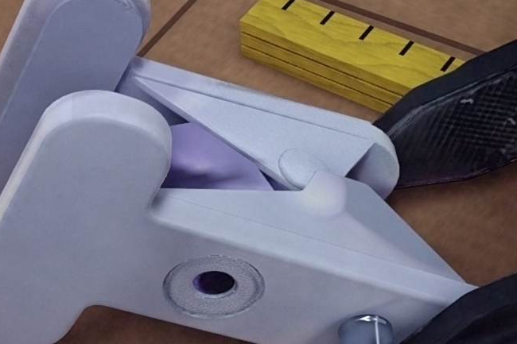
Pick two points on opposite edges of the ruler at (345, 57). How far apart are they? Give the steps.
Actual span ≈ 2.0 cm
Opposite edges: (332, 92), (359, 21)
Apparent span = sqrt((359 - 332)^2 + (92 - 21)^2) = 76 px
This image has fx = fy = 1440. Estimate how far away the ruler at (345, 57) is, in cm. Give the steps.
Depth = focal length * actual span / apparent span = 1440 * 2.0 / 76 = 37.9 cm
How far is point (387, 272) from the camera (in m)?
0.290
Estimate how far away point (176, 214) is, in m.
0.275
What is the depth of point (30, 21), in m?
0.289
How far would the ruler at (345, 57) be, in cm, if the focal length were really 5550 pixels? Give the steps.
Depth = focal length * actual span / apparent span = 5550 * 2.0 / 76 = 146.1 cm
